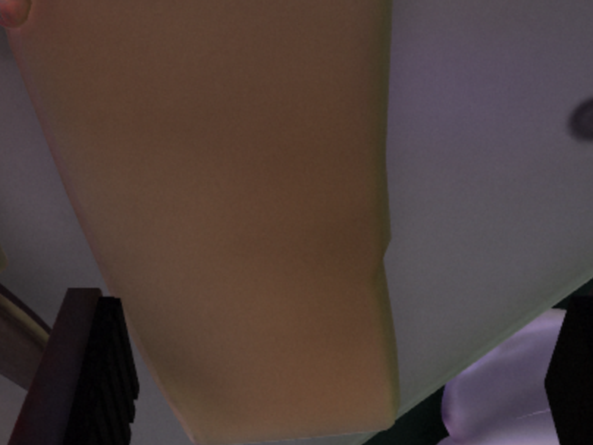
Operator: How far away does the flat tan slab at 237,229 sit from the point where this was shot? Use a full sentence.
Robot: The range from the camera to the flat tan slab at 237,229 is 143 mm.
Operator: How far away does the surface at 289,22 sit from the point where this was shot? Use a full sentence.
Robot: The range from the camera to the surface at 289,22 is 117 mm.
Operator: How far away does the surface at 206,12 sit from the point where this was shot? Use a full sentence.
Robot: The range from the camera to the surface at 206,12 is 116 mm.
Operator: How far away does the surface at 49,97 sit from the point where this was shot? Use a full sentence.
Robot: The range from the camera to the surface at 49,97 is 125 mm.
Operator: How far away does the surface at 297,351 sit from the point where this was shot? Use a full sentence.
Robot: The range from the camera to the surface at 297,351 is 164 mm.
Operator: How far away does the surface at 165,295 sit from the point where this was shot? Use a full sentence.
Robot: The range from the camera to the surface at 165,295 is 153 mm.
